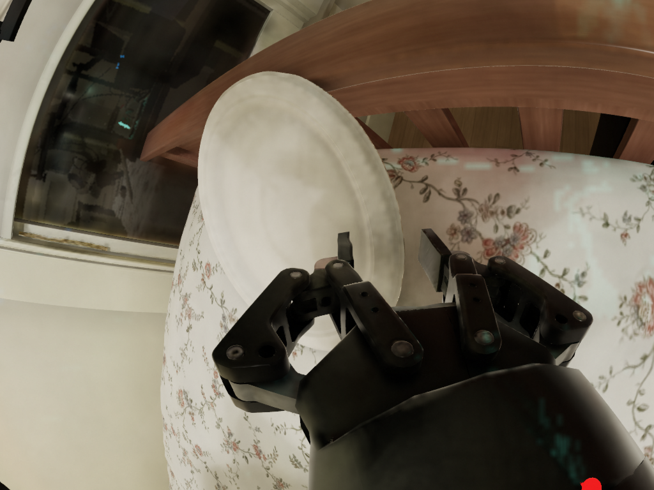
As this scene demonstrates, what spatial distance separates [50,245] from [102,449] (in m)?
0.679

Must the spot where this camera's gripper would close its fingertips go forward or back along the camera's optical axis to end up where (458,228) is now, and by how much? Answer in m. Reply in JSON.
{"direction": "forward", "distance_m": 0.033}

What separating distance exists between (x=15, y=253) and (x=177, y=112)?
0.488 meters

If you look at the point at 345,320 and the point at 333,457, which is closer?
the point at 333,457

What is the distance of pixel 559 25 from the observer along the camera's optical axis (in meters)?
0.064

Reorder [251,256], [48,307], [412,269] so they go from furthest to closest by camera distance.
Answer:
[48,307], [251,256], [412,269]

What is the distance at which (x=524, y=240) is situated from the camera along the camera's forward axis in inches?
6.71

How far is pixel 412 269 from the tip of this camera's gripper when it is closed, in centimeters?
6.0

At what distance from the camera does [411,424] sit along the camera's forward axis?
36 mm

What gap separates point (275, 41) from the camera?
2.373ft

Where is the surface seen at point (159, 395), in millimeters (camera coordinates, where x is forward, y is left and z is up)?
(687, 521, -469)

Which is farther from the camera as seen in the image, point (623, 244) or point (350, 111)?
point (350, 111)

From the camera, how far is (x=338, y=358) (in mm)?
78

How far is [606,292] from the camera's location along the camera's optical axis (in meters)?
0.121

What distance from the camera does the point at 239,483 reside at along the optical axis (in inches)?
13.01

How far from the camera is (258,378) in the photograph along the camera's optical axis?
0.250 feet

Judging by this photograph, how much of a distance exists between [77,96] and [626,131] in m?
0.900

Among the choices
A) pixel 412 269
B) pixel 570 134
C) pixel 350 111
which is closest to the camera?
pixel 412 269

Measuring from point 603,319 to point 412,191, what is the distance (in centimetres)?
18.5

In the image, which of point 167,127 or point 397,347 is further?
point 167,127

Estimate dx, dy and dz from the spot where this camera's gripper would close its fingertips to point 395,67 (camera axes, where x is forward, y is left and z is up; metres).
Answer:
(-0.044, -0.001, 0.093)

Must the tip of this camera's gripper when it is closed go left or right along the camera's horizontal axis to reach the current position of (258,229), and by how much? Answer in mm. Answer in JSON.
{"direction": "left", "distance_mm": 101}

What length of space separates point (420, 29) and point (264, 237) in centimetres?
21.6

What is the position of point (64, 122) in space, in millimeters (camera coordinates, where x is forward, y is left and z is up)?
(406, 600, 281)

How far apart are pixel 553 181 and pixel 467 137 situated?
946mm

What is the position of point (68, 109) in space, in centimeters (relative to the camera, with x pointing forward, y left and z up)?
(40.3, 59.3, 31.1)

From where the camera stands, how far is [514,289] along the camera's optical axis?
0.110 m
